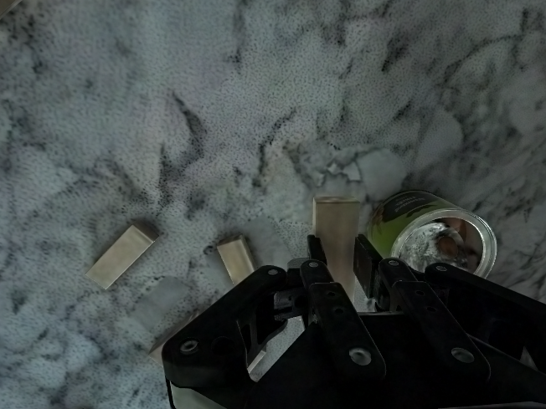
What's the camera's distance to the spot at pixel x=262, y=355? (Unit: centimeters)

The camera is 30.5 centimeters from the spot at pixel x=262, y=355.

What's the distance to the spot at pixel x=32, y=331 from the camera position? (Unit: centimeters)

The depth is 31.8 centimeters.

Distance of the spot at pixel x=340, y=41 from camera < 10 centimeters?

no

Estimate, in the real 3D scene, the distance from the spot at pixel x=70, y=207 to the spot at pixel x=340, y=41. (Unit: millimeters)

~286 millimeters

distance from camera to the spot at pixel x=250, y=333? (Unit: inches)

Its depth is about 4.0 inches.

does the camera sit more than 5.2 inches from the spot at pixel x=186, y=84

yes

